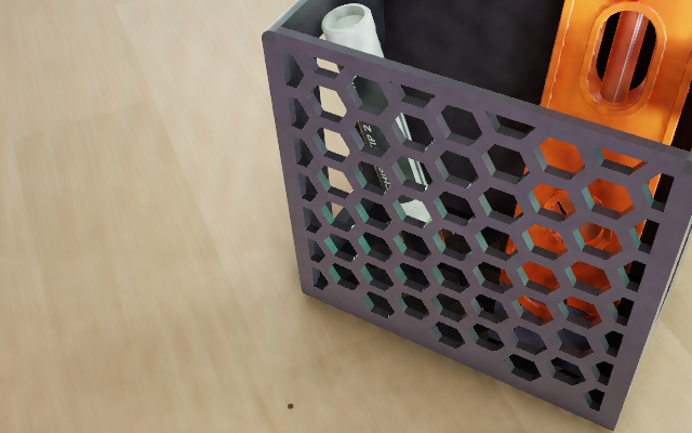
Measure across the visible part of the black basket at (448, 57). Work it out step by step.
Actual size ~ 13.9 cm
Edge pixels: (267, 72), (684, 258)
Apparent size = sqrt((684 - 267)**2 + (258 - 72)**2) = 457 px
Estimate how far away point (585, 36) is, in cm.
26.0
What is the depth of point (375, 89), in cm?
28.8
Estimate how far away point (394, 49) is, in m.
0.332
